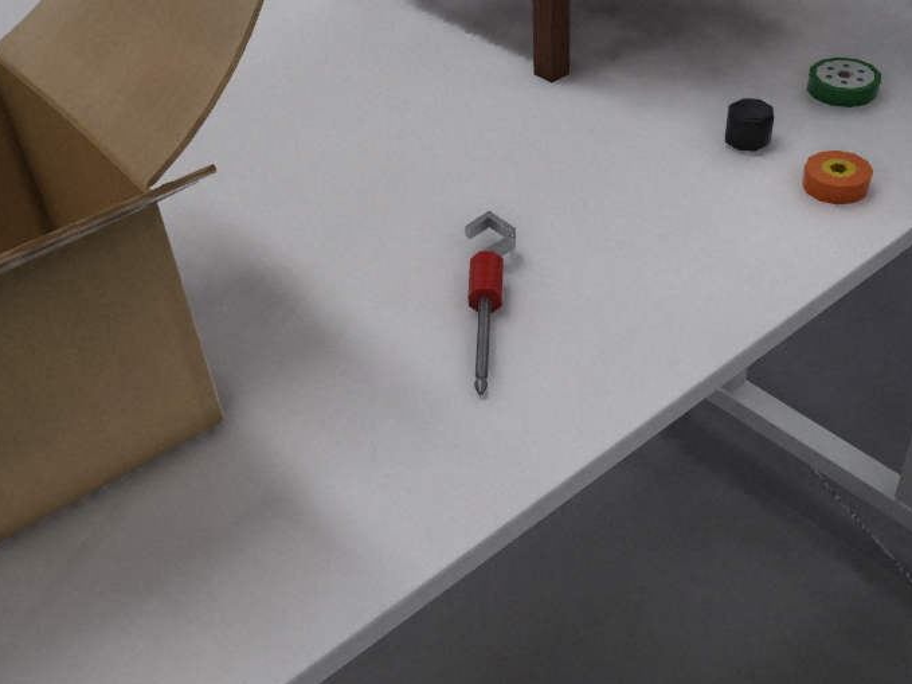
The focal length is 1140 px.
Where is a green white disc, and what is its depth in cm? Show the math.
Pixel: (842, 90)
Edge pixels: (807, 82), (880, 82)
Size in pixels = 880 − 807 = 73 px
Physical size ≈ 3.6 cm
Distance from the camera = focal length × physical size ÷ size in pixels = 1140 × 3.6 ÷ 73 = 56.2 cm
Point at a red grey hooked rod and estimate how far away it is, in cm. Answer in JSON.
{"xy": [480, 296], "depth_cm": 46.8}
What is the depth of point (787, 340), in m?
1.647
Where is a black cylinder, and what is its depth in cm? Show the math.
Pixel: (756, 126)
Edge pixels: (749, 98), (749, 151)
Size in pixels = 151 − 98 = 53 px
Physical size ≈ 2.6 cm
Distance from the camera = focal length × physical size ÷ size in pixels = 1140 × 2.6 ÷ 53 = 55.9 cm
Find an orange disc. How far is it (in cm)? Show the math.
Pixel: (850, 180)
Edge pixels: (803, 170), (870, 184)
Size in pixels = √((870 − 803)² + (184 − 170)²) = 68 px
Physical size ≈ 3.0 cm
Distance from the camera = focal length × physical size ÷ size in pixels = 1140 × 3.0 ÷ 68 = 50.3 cm
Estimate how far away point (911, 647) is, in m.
1.275
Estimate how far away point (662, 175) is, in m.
0.546
